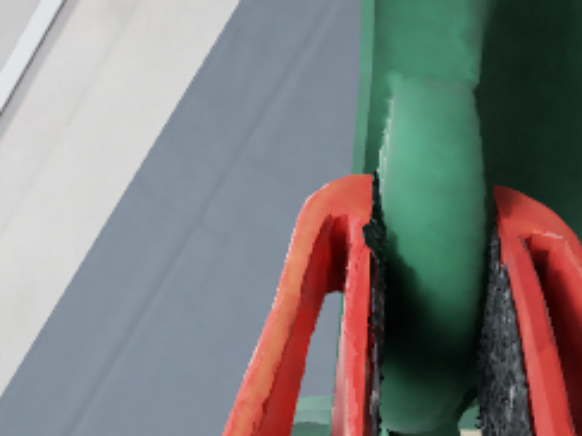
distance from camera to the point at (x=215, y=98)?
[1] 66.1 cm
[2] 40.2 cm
1
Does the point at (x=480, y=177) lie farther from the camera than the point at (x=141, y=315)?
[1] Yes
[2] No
2
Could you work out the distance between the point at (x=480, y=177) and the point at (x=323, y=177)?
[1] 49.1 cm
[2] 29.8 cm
1
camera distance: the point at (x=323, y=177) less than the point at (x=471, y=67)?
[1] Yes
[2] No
2
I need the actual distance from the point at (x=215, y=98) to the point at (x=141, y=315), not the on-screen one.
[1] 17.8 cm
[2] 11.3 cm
1
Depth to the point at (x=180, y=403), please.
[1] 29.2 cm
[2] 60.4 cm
2
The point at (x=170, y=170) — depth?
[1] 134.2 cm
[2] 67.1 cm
2
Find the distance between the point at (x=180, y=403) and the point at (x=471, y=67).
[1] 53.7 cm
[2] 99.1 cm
1
